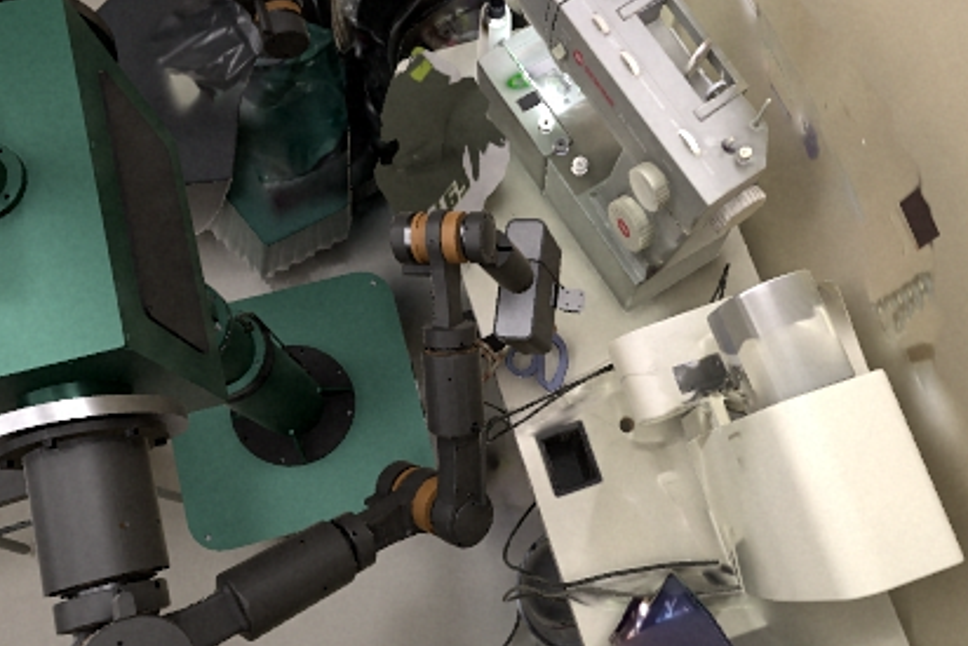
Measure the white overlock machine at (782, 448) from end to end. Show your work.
True size ~ 34.0 cm
Edges: (719, 301), (848, 601)
Size in pixels = sqrt((848 - 719)**2 + (601 - 301)**2) = 327 px
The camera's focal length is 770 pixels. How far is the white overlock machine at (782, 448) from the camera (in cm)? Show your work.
Distance from the camera = focal length * true size / size in pixels = 770 * 34.0 / 327 = 80.1 cm
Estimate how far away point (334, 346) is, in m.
1.595
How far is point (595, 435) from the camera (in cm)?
105.9
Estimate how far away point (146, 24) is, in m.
1.349
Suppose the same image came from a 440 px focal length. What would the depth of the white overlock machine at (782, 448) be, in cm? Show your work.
Distance from the camera = focal length * true size / size in pixels = 440 * 34.0 / 327 = 45.7 cm
